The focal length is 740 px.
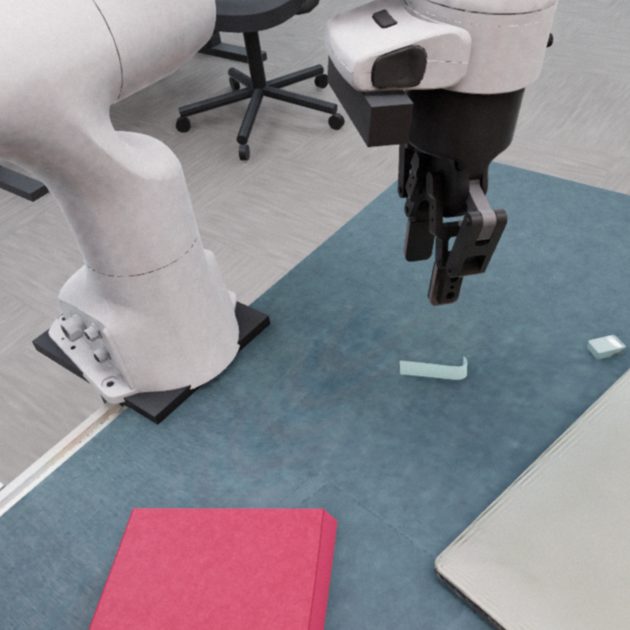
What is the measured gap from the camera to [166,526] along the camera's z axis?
60.4cm

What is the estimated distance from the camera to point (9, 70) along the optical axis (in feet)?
1.62

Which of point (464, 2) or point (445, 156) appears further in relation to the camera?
point (445, 156)

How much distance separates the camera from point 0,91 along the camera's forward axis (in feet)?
1.62

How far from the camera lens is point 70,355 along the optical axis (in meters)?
0.79

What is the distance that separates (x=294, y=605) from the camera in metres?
0.54

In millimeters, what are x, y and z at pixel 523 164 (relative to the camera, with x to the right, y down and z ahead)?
(673, -487, 2375)

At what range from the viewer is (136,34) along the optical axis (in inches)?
21.71

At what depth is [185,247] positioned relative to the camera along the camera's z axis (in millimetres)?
673

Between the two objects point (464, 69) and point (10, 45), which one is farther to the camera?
point (10, 45)

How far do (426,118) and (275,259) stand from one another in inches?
66.89

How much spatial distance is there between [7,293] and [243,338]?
1.61 metres

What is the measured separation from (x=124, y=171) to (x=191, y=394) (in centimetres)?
25.0

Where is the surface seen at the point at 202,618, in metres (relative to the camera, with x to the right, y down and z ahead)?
(-0.083, 0.223, 0.541)

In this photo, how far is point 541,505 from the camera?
58.8 centimetres

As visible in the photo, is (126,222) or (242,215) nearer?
(126,222)

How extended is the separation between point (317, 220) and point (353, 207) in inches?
4.89

